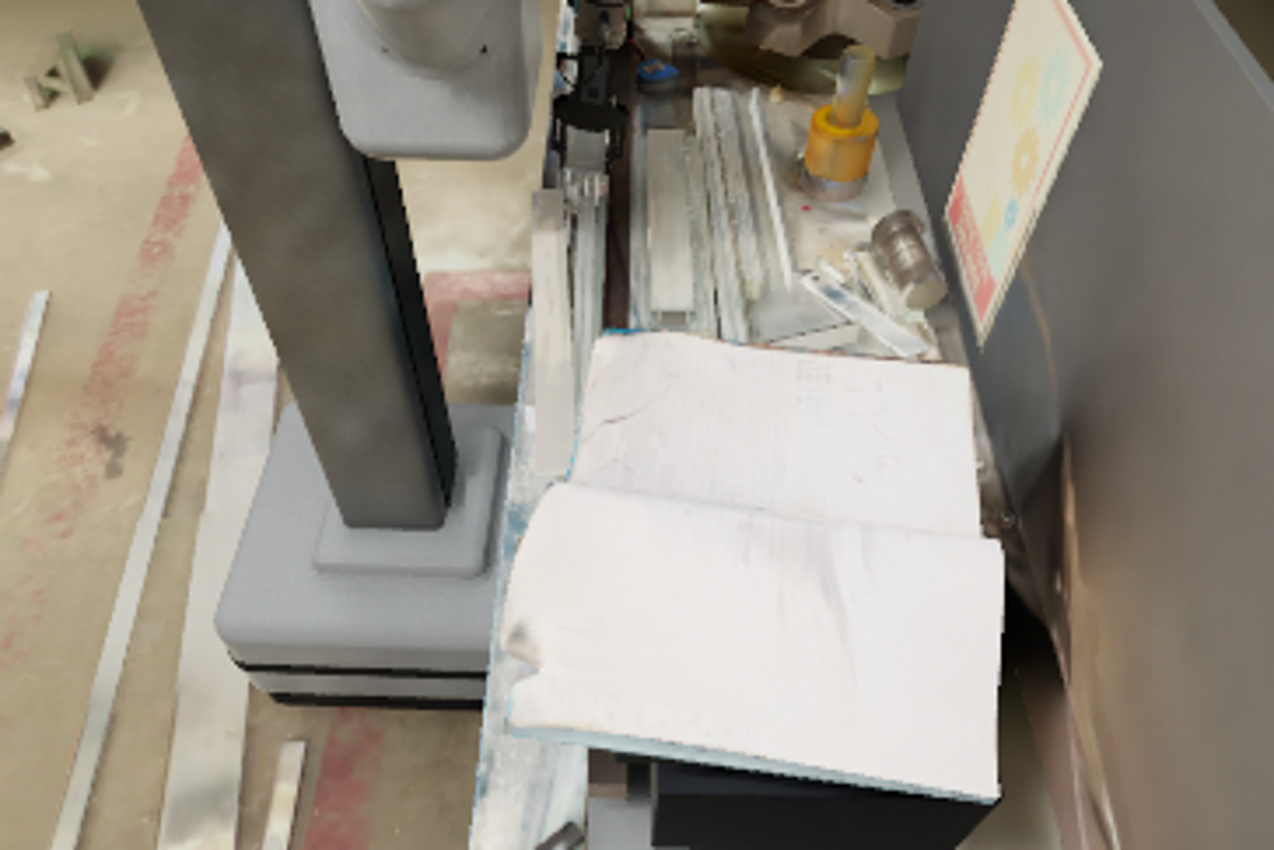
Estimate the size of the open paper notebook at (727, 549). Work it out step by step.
True span ≈ 33.0 cm
Endpoints: (529, 523), (1004, 587)
Span in the image = sqrt((1004 - 529)^2 + (587 - 523)^2) = 479 px
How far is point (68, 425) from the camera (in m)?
2.030
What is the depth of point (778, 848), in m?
0.705
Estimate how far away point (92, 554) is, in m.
1.832
